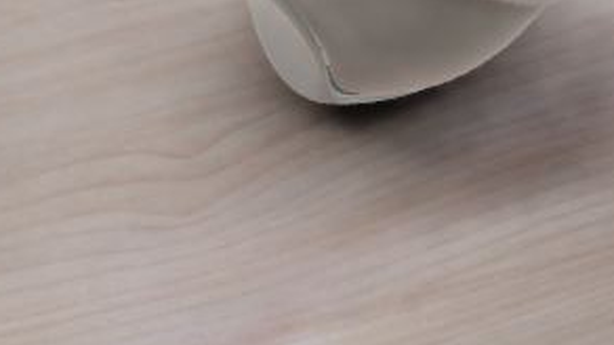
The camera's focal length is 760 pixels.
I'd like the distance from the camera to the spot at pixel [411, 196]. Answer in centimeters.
~24.1cm
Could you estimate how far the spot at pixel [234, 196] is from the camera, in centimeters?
~25.0cm
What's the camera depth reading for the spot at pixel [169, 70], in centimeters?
~29.6cm
